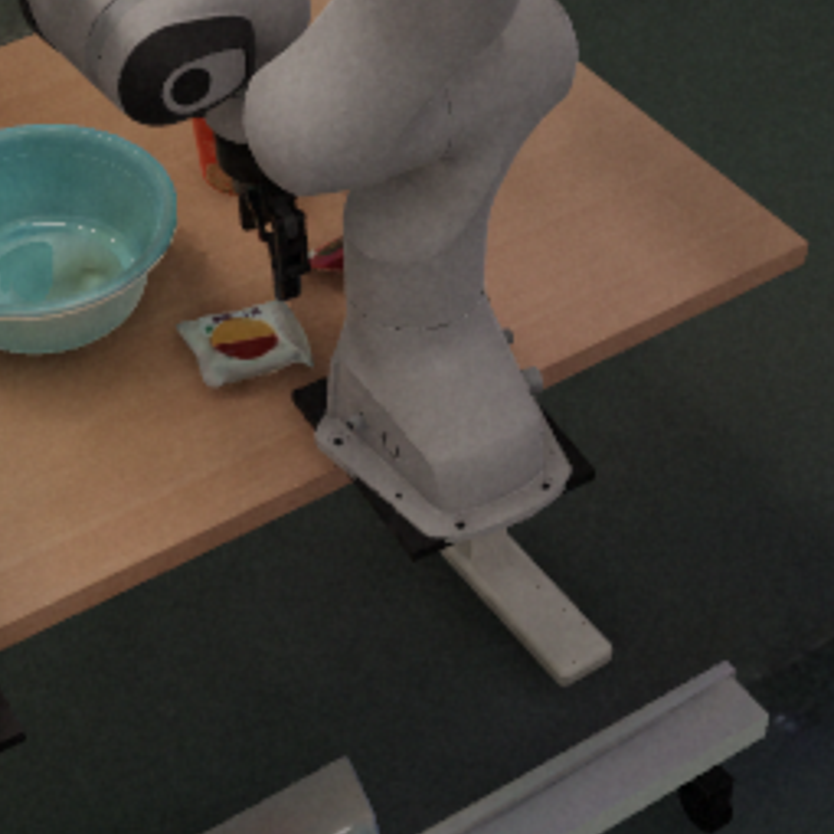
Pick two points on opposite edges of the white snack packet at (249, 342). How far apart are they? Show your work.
True size ≈ 9.5 cm
Edge pixels: (196, 356), (304, 329)
Size in pixels = √((304 − 196)² + (356 − 329)²) = 111 px
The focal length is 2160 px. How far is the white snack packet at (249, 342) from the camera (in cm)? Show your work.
Depth = focal length × true size ÷ size in pixels = 2160 × 9.5 ÷ 111 = 184.9 cm
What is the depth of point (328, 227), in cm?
196.1
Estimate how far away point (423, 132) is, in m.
1.508
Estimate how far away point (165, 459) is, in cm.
177.3
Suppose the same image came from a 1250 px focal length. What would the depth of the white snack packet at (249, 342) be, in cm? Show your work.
Depth = focal length × true size ÷ size in pixels = 1250 × 9.5 ÷ 111 = 107.0 cm
